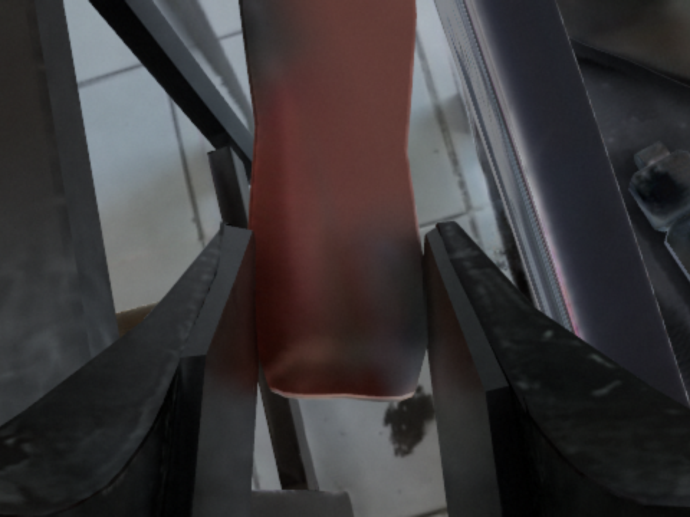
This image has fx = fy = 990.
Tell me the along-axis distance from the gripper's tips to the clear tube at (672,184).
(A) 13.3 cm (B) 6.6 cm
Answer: B
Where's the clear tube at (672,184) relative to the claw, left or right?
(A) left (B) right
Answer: B
